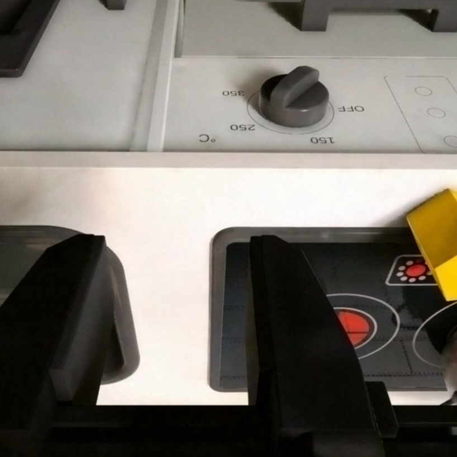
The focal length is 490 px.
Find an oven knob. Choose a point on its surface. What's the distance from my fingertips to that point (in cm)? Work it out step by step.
Where the fingertips would meet: at (178, 268), depth ~ 11.4 cm
Oven knob: at (285, 106), depth ~ 26.6 cm
Forward = object depth - fingertip depth = 26.6 - 11.4 = 15.2 cm
Right of the fingertips ~ 4.7 cm
Down from the fingertips ~ -6.6 cm
Straight-line distance = sqrt(forward**2 + right**2 + down**2) = sqrt(15.2**2 + 4.7**2 + (-6.6)**2) = 17.2 cm
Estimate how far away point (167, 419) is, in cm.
7.9
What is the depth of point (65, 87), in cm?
30.1
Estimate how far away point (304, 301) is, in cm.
8.9
